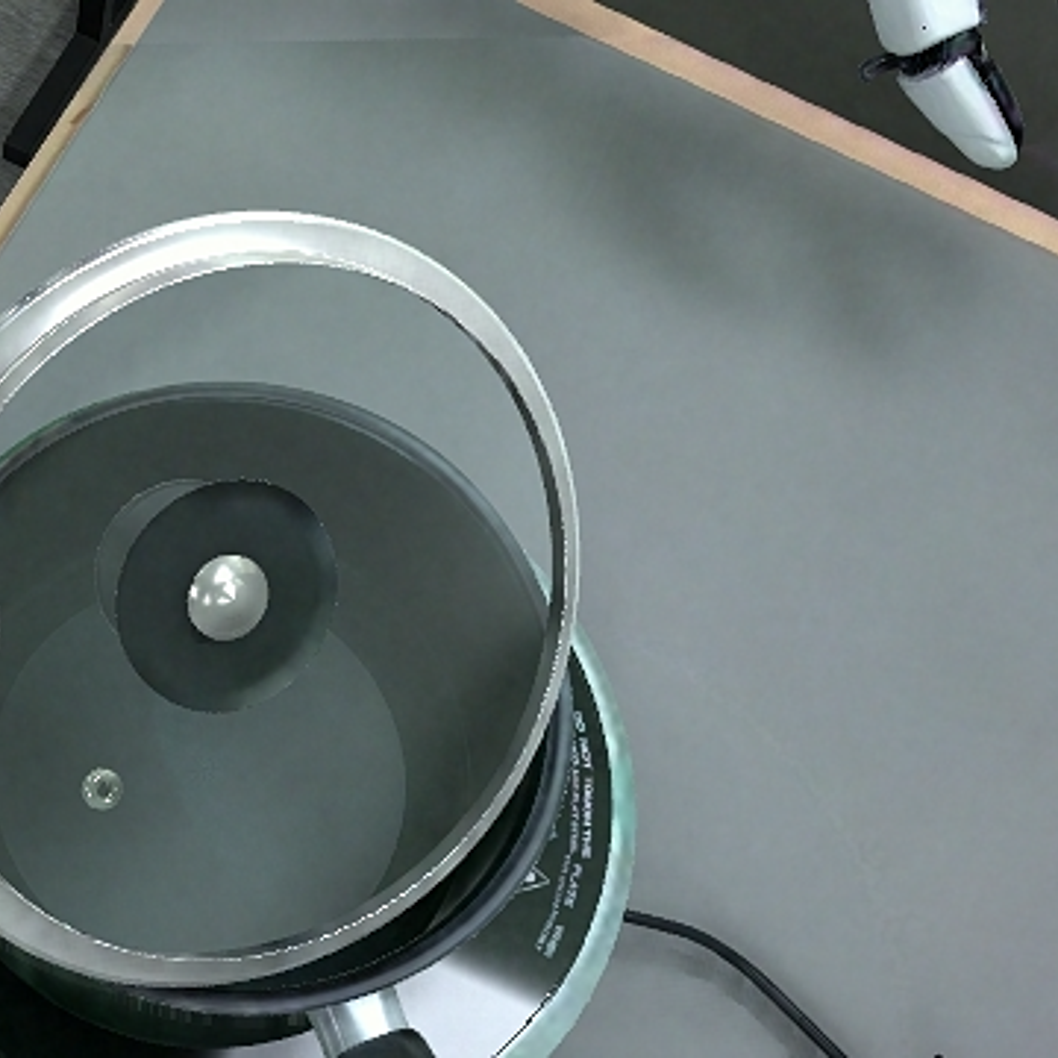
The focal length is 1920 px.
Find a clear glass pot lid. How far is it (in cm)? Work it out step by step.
Position in the image: (392, 542)
Edge pixels: (172, 986), (271, 212)
Size in pixels = √((271 − 172)² + (986 − 212)²) = 780 px
Actual size ≈ 19.3 cm
Distance from the camera = focal length × actual size / size in pixels = 1920 × 19.3 / 780 = 47.5 cm
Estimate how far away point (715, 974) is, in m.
0.693
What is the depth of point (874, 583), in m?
0.784
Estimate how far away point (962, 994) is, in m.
0.708
